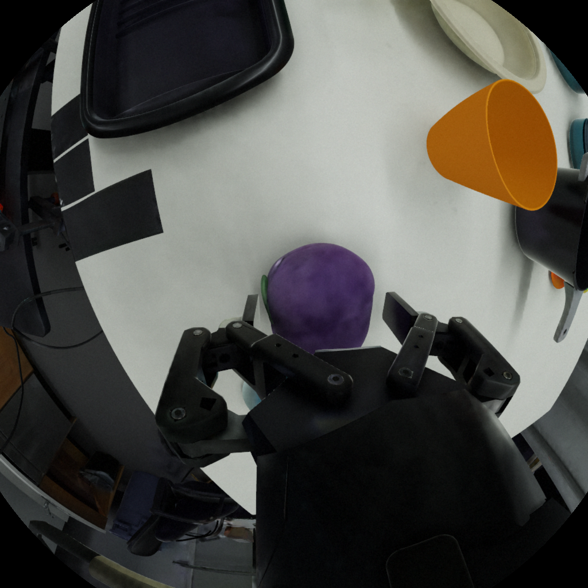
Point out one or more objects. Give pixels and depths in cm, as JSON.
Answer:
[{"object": "black chair", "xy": [200, 490], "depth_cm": 100.3}, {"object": "orange cup", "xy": [469, 139], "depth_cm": 8.6}]

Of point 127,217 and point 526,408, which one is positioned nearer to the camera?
point 127,217

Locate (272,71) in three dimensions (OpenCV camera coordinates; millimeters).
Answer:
(-12, -126, 98)

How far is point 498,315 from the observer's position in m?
0.212

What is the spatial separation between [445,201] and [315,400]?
0.596 feet

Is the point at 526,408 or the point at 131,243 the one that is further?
the point at 526,408

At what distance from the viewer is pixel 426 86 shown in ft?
0.401

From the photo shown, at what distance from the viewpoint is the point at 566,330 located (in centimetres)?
14.5

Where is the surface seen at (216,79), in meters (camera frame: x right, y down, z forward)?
(-0.045, -0.125, 0.099)

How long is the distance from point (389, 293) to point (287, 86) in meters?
0.160

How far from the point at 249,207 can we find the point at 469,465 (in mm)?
170

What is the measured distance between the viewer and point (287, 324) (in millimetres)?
131

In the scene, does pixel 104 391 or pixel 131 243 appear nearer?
pixel 131 243

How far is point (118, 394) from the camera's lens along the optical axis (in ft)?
4.133

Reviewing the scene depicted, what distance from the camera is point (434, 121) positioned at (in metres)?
0.135

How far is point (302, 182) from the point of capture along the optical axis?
0.504ft

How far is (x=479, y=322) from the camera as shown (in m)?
0.213

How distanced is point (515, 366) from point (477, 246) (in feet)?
0.814
